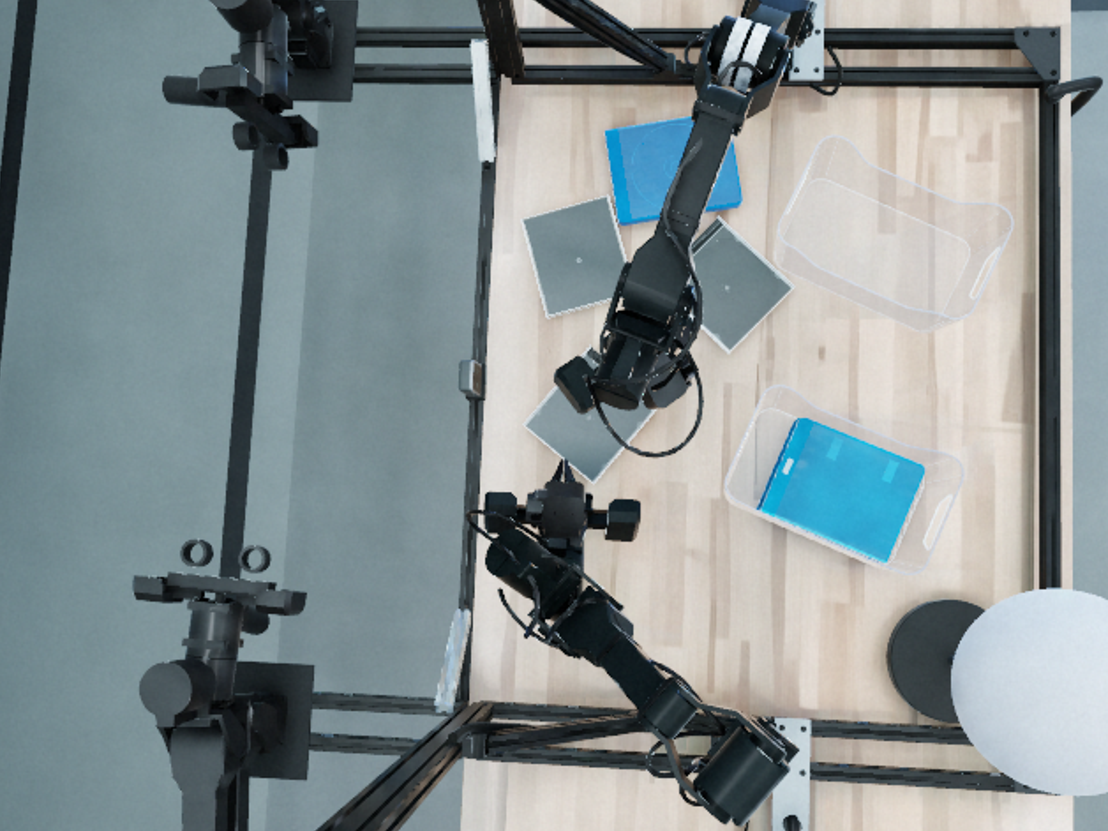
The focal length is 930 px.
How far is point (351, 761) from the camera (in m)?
1.985
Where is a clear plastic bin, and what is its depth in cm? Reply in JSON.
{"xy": [748, 461], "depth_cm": 123.7}
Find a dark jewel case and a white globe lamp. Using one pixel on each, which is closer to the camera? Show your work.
Dark jewel case: pixel (583, 263), depth: about 126.9 cm
White globe lamp: pixel (1100, 669), depth: about 80.5 cm
Depths: 80.5 < 126.9
Answer: white globe lamp
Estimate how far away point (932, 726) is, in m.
1.187
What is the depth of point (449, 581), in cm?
200.6
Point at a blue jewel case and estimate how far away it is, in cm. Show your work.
Location: (877, 494)
Edge pixels: (780, 462), (906, 515)
Span in the image = sqrt((906 - 780)^2 + (515 - 462)^2) = 137 px
Physical span: about 17.2 cm
Distance from the camera = focal length * physical span / span in the image = 930 * 17.2 / 137 = 116.8 cm
